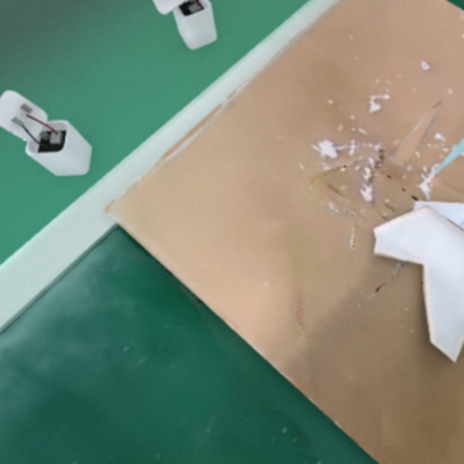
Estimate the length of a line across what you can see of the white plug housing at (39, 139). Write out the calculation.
True size ≈ 3.4 cm
Endpoints: (28, 155), (53, 121)
Apparent size = √((53 − 28)² + (155 − 121)²) = 42 px
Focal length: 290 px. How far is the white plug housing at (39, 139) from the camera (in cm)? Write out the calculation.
Distance = focal length × true size / apparent size = 290 × 3.4 / 42 = 23.5 cm
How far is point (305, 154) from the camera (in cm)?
25.0
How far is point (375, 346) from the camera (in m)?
0.21
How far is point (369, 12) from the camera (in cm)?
29.3
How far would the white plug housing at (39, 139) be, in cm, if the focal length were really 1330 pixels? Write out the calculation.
Distance = focal length × true size / apparent size = 1330 × 3.4 / 42 = 107.7 cm
